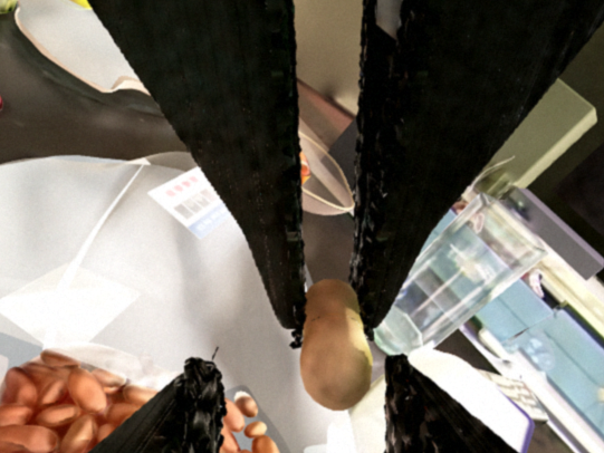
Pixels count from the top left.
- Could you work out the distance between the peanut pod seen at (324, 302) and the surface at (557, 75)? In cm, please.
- About 5.7 centimetres
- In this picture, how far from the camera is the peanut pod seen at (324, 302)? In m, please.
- About 0.099 metres
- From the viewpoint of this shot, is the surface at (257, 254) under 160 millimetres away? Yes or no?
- Yes
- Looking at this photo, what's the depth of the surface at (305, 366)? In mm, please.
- About 89 millimetres
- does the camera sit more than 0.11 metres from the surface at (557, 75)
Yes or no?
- No
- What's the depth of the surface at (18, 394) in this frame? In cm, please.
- About 18.9 centimetres
